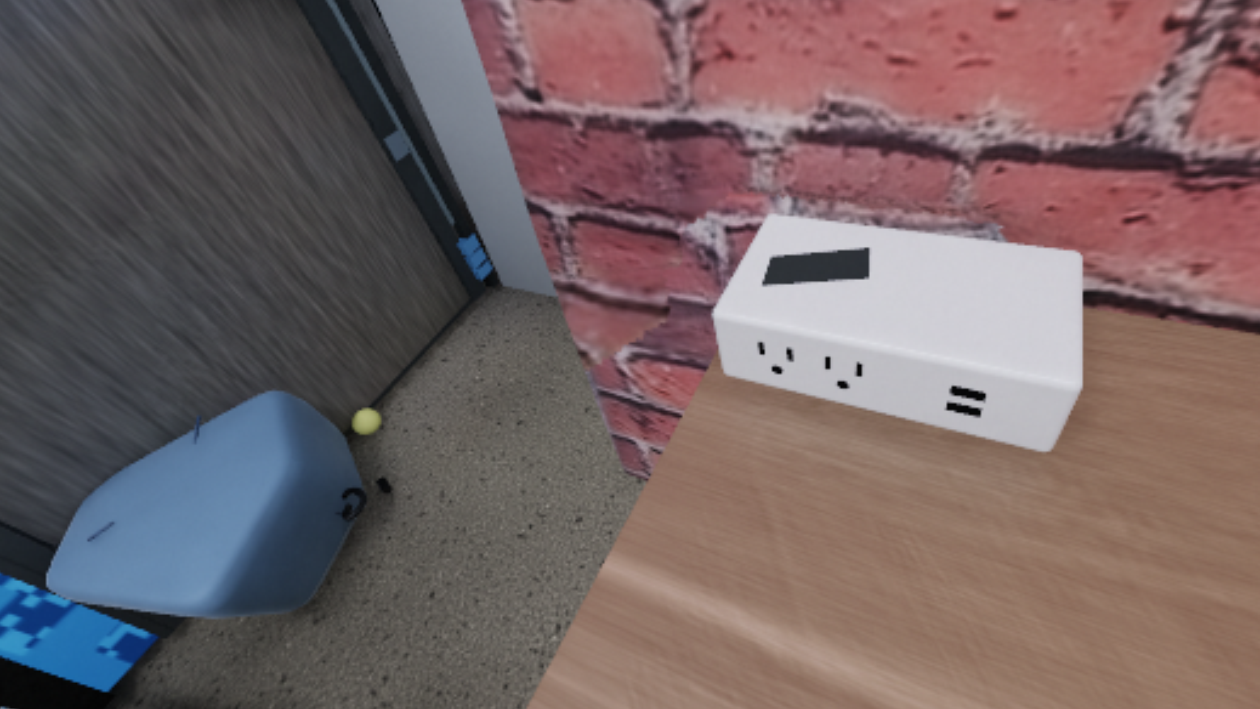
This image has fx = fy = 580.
How much is the width of the white power outlet box at [850, 309] in centimetres?

8.4 centimeters.

When you look at this photo, can you tell me which of the two, the white power outlet box at [850, 309] or the blue bag at [134, 540], is positioned farther away from the camera that took it?

The blue bag.

Determine the distance from the blue bag at [134, 540] to the white power outlet box at [850, 309]. In centimetres, please.

126.0 centimeters.

